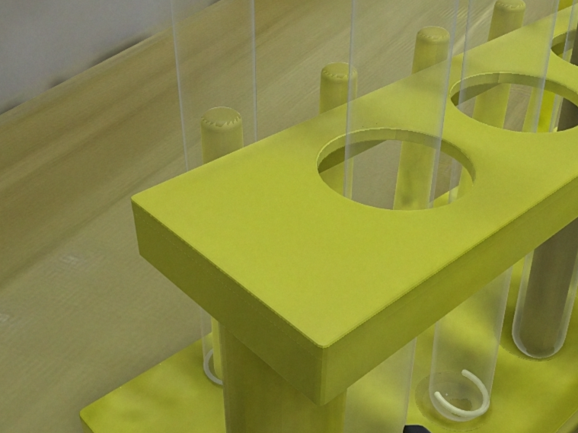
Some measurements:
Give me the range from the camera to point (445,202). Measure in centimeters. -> 23.5
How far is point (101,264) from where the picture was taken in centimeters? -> 22.6
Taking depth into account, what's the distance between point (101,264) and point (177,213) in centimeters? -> 14.1
